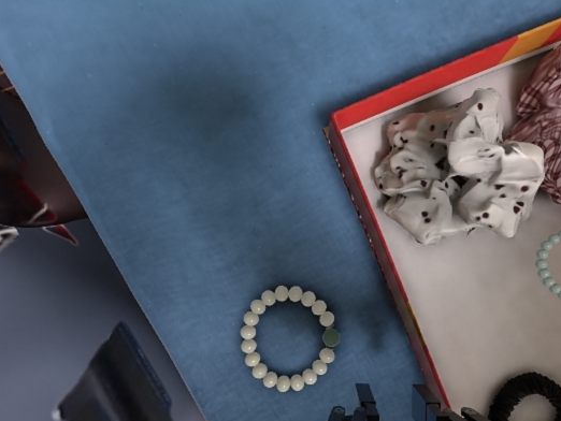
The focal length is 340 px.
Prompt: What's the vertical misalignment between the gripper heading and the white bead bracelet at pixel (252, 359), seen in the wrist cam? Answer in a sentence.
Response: Shift 0.9 centimeters up to line up.

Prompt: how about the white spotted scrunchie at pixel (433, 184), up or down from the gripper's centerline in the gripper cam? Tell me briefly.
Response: Up.

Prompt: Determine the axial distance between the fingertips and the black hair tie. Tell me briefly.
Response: 3.8 centimeters or so.

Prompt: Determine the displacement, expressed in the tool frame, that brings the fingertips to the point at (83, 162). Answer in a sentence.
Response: Shift 19.5 centimeters to the left, 13.8 centimeters up and 5.1 centimeters forward.

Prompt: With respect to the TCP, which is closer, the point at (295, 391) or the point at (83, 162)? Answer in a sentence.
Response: It's the point at (295, 391).

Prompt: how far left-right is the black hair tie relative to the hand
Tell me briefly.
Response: Maybe 9.5 centimeters to the right.

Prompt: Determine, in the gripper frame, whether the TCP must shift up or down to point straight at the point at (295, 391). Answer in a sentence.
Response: To aim directly at the point at (295, 391), the end effector must shift, in its own frame, down.

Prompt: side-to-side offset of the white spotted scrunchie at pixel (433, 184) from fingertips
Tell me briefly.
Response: Should be 2.6 centimeters to the right.

